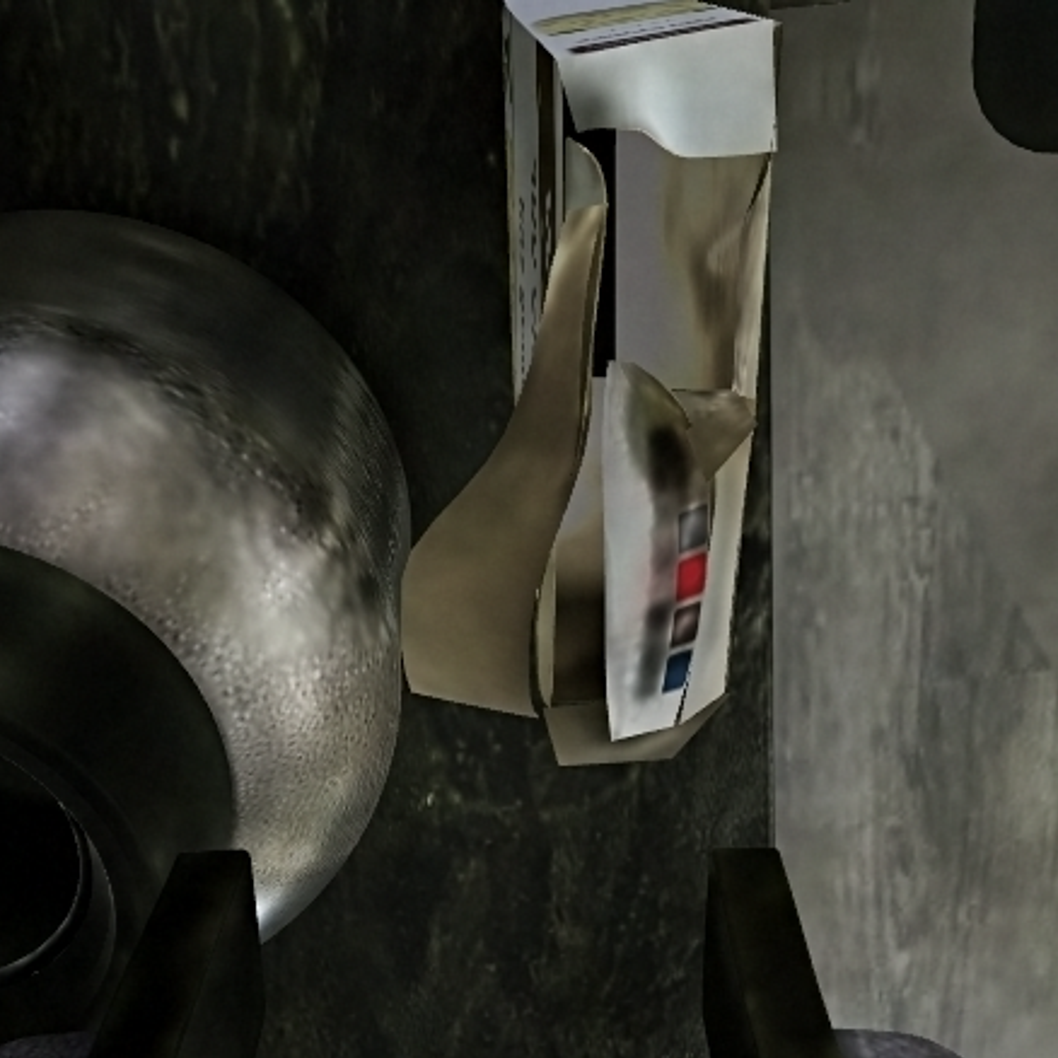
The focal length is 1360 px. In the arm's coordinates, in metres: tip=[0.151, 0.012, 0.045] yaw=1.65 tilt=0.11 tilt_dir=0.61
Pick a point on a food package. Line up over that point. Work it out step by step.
Food package: at (692, 167)
Going straight down, the gripper lands at: (474, 670)
Gap right in the image ≈ 0.038 m
Gap up in the image ≈ 0.059 m
Image right, in the arm's axes = (cos(yaw), sin(yaw)) = (cos(1.65), sin(1.65)) = (-0.079, 0.997)
Image up, in the arm's axes = (-sin(yaw), cos(yaw)) = (-0.997, -0.079)
Move = gap right · image right + gap up · image up = 0.038 · (-0.079, 0.997) + 0.059 · (-0.997, -0.079) = (-0.062, 0.033) m
Target = tip + move = (0.151, 0.012) + (-0.062, 0.033) = (0.089, 0.045) m
Length of the move = √((-0.062)² + 0.033²) = 0.070 m
Lined up to begin with (within 0.02 m)? 0.070 ≥ 0.02, so no
